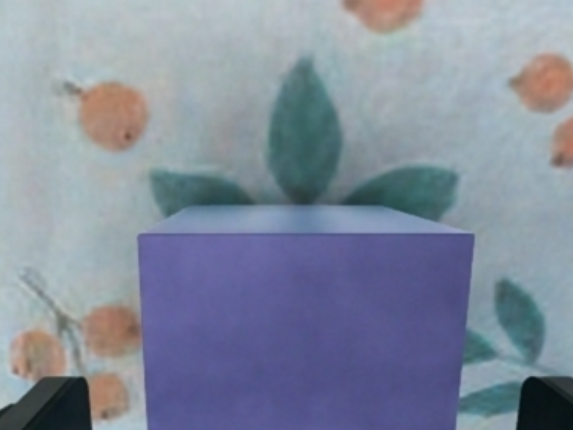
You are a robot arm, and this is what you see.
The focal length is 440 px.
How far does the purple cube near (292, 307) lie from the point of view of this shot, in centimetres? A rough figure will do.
9
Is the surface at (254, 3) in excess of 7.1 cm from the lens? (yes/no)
yes
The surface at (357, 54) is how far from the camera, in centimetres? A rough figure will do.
16
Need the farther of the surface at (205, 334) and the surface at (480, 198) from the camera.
surface at (480, 198)
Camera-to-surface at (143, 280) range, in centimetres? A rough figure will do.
9
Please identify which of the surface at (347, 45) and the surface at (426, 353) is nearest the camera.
surface at (426, 353)
